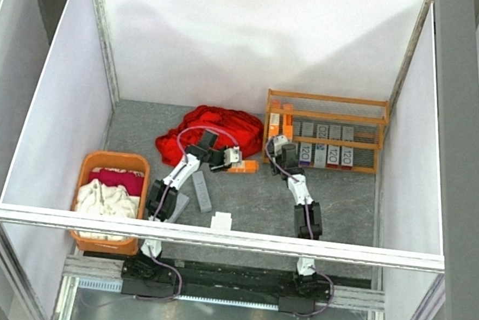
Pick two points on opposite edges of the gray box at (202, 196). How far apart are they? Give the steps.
True size ≈ 17.4 cm
Opposite edges: (196, 172), (206, 211)
Size in the image = √((206 − 196)² + (211 − 172)²) = 40 px
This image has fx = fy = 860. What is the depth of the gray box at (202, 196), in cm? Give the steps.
Distance = focal length × true size / size in the image = 860 × 17.4 / 40 = 374.1 cm
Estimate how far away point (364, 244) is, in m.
3.490
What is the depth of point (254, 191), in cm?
357.0
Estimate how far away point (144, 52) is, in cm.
345.0
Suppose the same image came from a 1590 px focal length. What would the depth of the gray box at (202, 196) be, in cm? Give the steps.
Distance = focal length × true size / size in the image = 1590 × 17.4 / 40 = 691.6 cm
